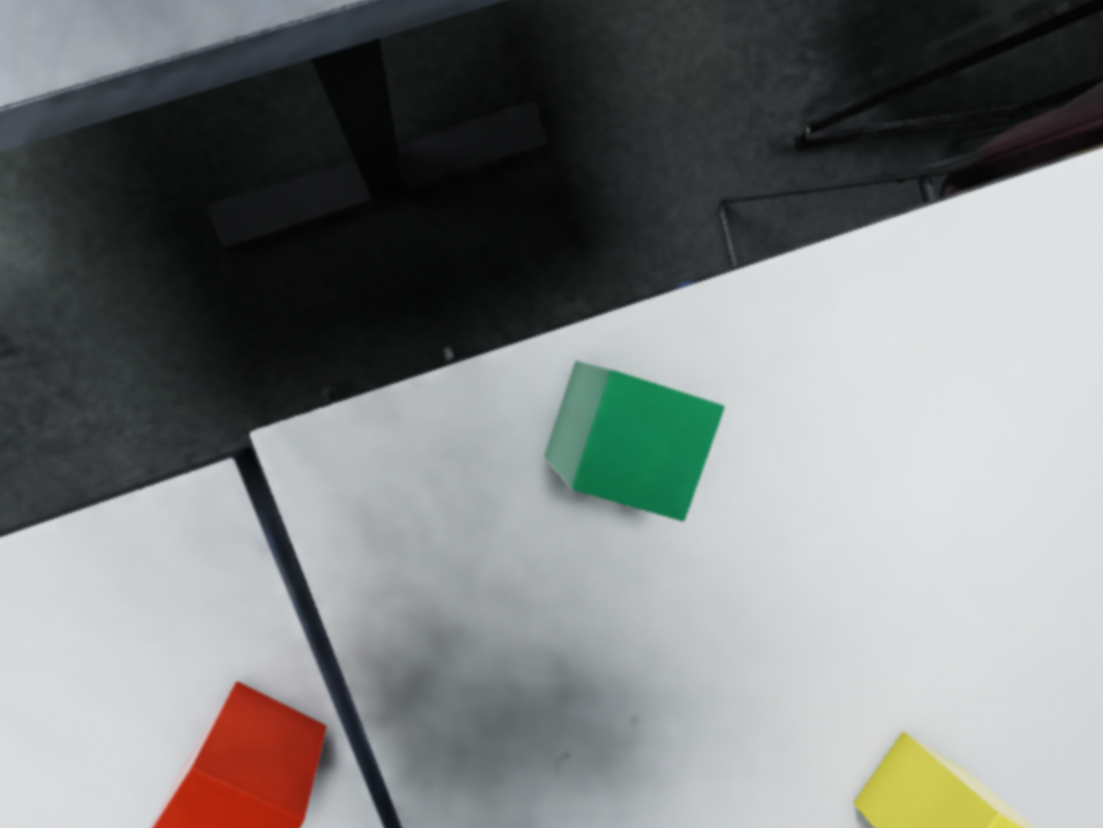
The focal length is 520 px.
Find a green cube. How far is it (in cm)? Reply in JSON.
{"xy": [601, 416], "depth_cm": 20.0}
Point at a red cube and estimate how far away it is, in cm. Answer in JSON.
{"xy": [266, 750], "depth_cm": 22.3}
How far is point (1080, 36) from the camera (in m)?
1.039
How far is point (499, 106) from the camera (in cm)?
94.1
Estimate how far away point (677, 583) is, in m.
0.265
